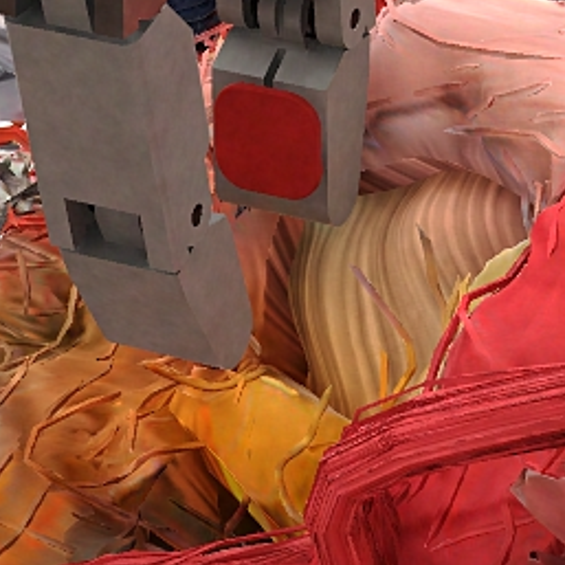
From where the picture was taken, the surface at x=273, y=271 is about 119.1 centimeters away.
Along the camera's viewing axis, the surface at x=275, y=111 is 114.4 centimeters out.
Measured from the camera, the surface at x=337, y=122 is 114.7 centimeters away.
The surface at x=297, y=192 is at a depth of 115.2 centimeters.
